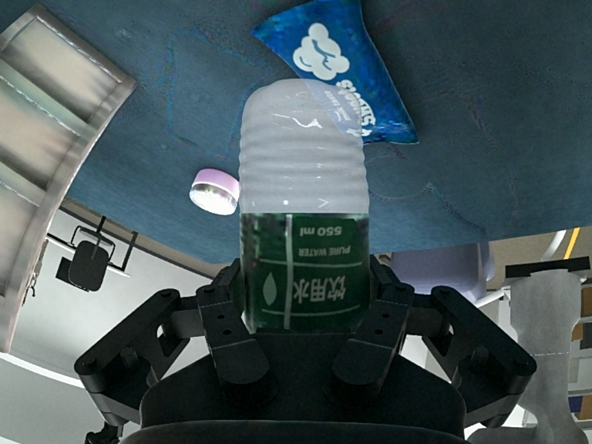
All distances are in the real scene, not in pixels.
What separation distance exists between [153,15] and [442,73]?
19.6cm

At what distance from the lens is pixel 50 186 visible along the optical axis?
0.137 metres

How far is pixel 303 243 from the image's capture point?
0.346 ft

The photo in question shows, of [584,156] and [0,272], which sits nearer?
[0,272]

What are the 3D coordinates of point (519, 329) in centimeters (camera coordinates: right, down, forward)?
(39.3, 18.9, 34.4)

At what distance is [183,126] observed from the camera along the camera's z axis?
24.6 cm

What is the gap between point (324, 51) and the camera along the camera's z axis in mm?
134

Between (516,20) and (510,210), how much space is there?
0.219 metres

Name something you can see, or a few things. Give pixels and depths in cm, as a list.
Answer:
- round container [229,185]: 31.1 cm

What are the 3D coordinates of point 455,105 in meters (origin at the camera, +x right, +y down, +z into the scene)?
(0.111, -0.081, 0.158)

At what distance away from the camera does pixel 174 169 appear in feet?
1.088

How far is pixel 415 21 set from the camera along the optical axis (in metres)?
0.114

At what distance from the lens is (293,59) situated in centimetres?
14.5

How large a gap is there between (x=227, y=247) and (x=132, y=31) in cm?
51.6

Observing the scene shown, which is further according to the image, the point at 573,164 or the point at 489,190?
the point at 489,190

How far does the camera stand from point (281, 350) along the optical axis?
74 mm

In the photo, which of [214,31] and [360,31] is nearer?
[360,31]

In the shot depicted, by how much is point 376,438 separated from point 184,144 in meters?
0.304
